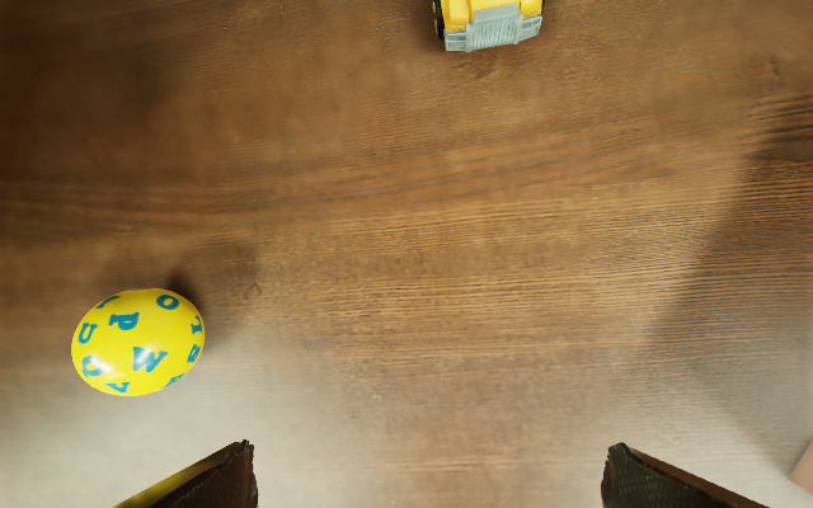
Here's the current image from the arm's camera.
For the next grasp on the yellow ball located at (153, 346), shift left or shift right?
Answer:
I'm going with left.
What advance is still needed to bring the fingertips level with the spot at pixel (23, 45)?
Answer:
Approximately 23.4 centimeters.
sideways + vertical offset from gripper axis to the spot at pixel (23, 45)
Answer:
The sideways and vertical offset from the gripper's axis to the spot at pixel (23, 45) is 30.9 centimeters left and 17.5 centimeters up.
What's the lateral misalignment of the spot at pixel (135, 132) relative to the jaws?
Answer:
That's 20.7 centimeters left.
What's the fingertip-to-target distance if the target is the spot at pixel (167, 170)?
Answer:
Something like 27.7 centimeters.
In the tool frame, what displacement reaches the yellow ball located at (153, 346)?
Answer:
Move 14.5 centimeters left, 2.4 centimeters down and 11.7 centimeters forward.
